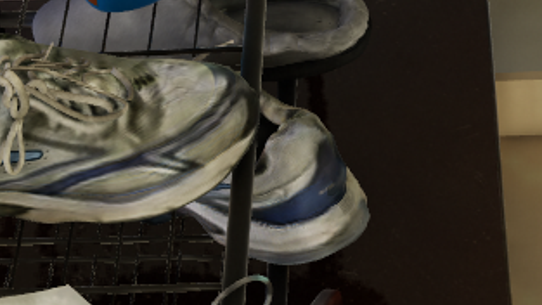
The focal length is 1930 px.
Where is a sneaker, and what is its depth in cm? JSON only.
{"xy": [141, 148], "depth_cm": 112.5}
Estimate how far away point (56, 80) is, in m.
1.119
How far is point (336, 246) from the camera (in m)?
1.294
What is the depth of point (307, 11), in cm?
147.2
